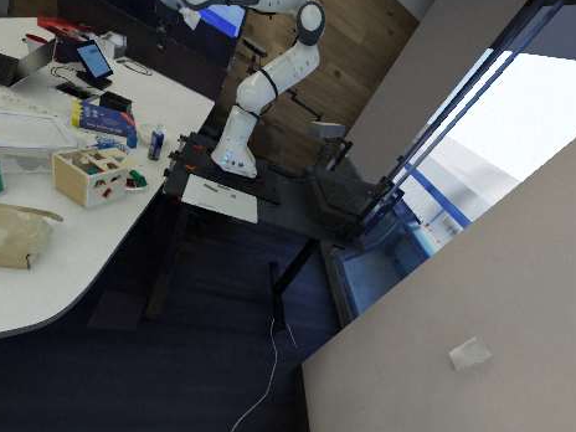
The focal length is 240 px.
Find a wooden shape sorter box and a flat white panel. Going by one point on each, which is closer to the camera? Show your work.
Wooden shape sorter box: at (62, 173), depth: about 79.7 cm
Flat white panel: at (205, 196), depth: about 97.2 cm
Depths: 79.7 < 97.2
Answer: wooden shape sorter box
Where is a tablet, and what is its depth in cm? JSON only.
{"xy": [85, 55], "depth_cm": 133.6}
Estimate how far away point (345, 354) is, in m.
1.215
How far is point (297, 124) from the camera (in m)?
2.852
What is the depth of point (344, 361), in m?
1.207
